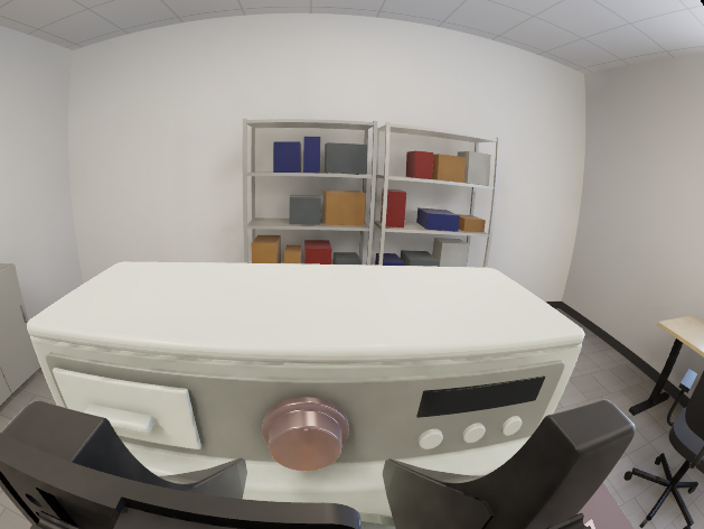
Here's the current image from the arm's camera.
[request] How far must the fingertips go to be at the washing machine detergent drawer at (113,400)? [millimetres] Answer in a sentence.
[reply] Measured at the fingertips, my distance to the washing machine detergent drawer at (113,400) is 127 millimetres.
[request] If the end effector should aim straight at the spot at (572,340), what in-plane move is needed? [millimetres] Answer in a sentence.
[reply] To face the spot at (572,340) head-on, the hand should translate 166 millimetres to the right and 39 millimetres up.
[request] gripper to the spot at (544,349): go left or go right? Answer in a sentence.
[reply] Aligning the TCP with the spot at (544,349) requires a shift to the right.
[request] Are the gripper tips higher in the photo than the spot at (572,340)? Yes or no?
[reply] No.
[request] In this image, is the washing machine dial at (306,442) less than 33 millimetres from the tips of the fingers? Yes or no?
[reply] yes
